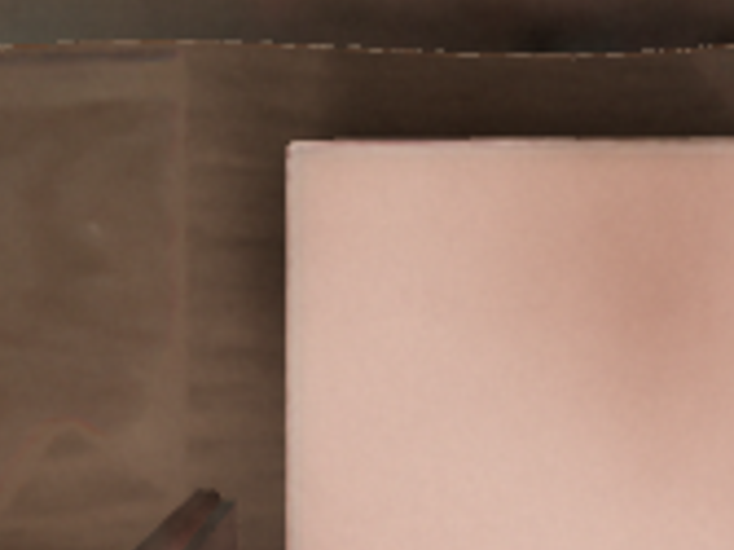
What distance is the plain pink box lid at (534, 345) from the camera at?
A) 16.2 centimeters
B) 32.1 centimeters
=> A
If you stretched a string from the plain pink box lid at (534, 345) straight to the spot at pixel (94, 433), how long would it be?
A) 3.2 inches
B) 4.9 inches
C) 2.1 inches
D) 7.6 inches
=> A
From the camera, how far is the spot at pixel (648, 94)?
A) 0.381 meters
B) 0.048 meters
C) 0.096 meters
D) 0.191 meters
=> D
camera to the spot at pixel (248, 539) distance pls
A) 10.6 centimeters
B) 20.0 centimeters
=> B
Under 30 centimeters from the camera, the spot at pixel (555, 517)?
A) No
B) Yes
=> B
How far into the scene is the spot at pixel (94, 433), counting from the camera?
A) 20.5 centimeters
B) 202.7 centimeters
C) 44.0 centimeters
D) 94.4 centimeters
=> A
